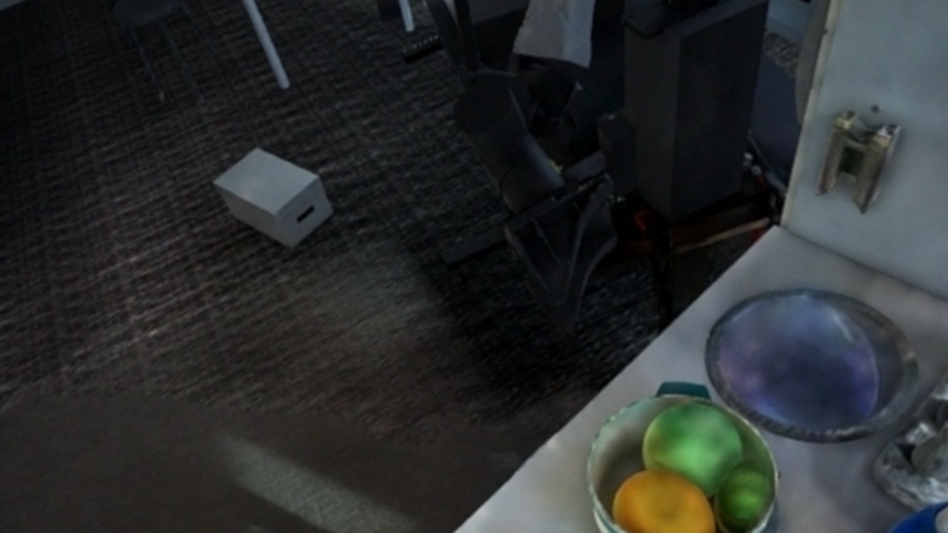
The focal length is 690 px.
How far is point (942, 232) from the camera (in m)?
0.570
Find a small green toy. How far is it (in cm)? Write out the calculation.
Pixel: (742, 478)
Edge pixels: (723, 531), (758, 461)
Size in pixels = sqrt((758 - 723)**2 + (531 - 461)**2) = 78 px
Physical size ~ 5.4 cm
Depth = focal length * physical size / size in pixels = 690 * 5.4 / 78 = 47.8 cm
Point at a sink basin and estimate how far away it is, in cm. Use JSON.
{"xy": [830, 346], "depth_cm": 65.0}
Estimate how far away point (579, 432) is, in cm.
60.4
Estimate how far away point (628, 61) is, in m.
1.086
